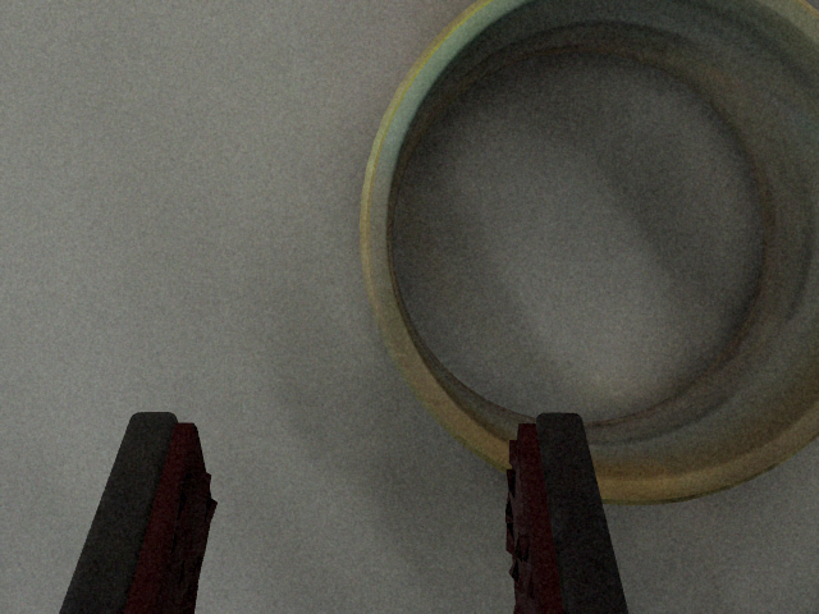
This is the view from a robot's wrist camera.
What is the distance that the fingertips are from the spot at pixel 156,15 in inches? Number only.
5.2

Are my fingertips within 3 inches of the spot at pixel 49,47? Answer yes or no.
No.

How far to the left or right of where the gripper is pointing is the spot at pixel 218,91 in inches? Number only. Count right as positive.
-1.4

